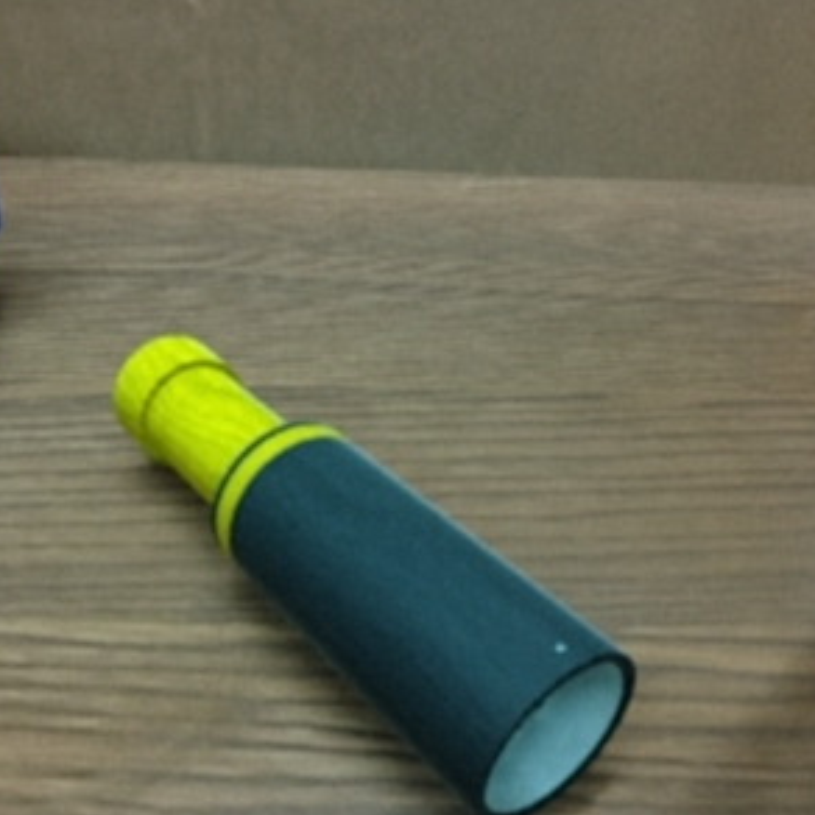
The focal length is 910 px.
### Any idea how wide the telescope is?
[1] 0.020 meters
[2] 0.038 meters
2

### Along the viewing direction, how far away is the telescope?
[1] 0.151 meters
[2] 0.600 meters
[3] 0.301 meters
1

